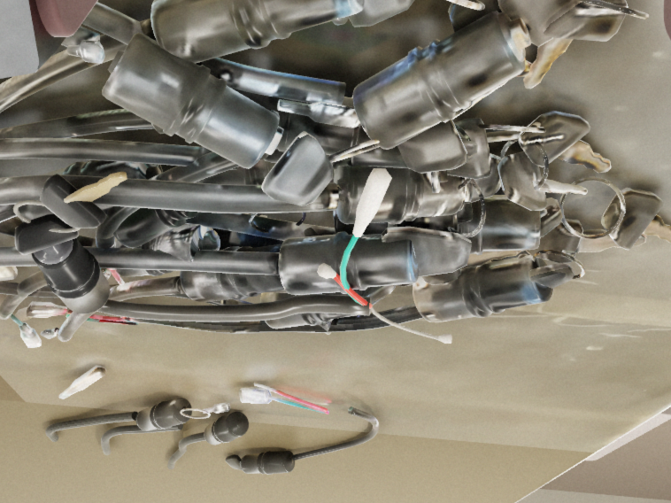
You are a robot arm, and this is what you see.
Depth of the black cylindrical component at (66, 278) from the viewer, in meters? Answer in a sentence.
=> The range from the camera to the black cylindrical component at (66, 278) is 0.351 meters.
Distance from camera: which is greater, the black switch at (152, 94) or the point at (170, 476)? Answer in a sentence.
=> Of the two, the black switch at (152, 94) and the point at (170, 476), the farther is the point at (170, 476).
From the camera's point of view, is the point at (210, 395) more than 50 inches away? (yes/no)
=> no
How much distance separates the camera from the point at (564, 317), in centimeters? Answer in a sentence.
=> The point at (564, 317) appears at a camera distance of 49.9 centimeters.
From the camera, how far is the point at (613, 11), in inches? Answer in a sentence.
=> Looking through the camera, the point at (613, 11) is about 10.0 inches away.
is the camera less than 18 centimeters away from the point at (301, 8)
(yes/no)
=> no
